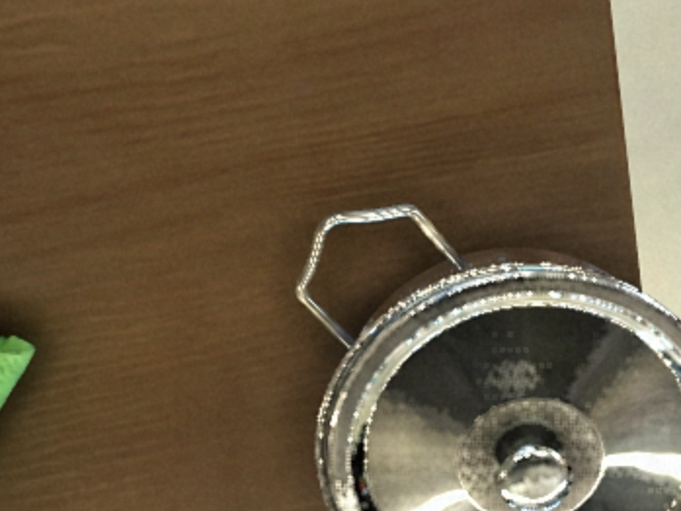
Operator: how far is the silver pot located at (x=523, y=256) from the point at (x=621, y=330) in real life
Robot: Approx. 30 mm
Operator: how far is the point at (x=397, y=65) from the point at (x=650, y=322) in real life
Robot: Approx. 85 mm
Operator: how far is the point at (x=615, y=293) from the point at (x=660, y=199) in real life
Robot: Approx. 789 mm
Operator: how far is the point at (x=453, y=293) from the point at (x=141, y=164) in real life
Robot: Approx. 85 mm
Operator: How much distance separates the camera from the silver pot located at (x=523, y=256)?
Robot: Approx. 225 mm
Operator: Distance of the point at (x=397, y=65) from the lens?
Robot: Approx. 224 mm
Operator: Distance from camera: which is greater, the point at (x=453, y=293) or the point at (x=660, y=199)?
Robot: The point at (x=660, y=199)
